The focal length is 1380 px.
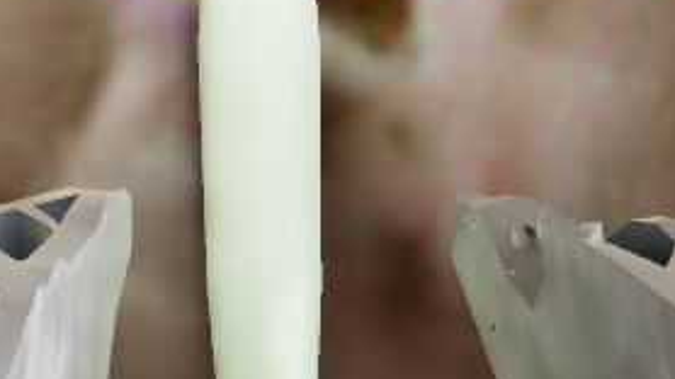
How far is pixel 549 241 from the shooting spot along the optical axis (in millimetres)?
83

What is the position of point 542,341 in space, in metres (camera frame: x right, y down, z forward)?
(0.012, 0.009, 0.085)

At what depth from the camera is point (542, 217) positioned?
0.276ft

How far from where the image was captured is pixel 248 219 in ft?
0.382

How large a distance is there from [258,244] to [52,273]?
0.050 m

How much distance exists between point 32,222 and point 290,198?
3.7cm

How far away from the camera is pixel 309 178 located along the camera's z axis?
11.8 cm

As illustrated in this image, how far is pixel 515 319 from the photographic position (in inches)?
3.56

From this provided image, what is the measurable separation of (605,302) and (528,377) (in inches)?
0.60

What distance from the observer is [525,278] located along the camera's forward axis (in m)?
0.089

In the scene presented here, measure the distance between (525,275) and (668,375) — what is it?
0.023 m

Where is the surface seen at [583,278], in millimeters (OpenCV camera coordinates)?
(13, 5, 77)

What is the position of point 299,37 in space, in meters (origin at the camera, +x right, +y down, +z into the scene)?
(-0.003, -0.013, 0.118)

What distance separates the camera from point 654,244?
87 millimetres

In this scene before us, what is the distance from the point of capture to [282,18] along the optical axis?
0.118m

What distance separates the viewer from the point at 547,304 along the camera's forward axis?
3.30 inches
